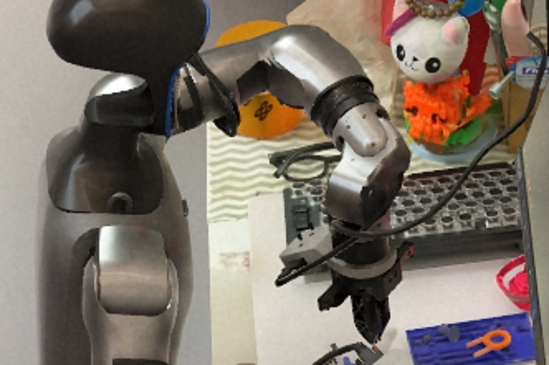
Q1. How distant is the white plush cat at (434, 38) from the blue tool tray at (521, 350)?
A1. Somewhere around 0.38 m.

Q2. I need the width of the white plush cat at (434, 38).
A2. roughly 0.08 m

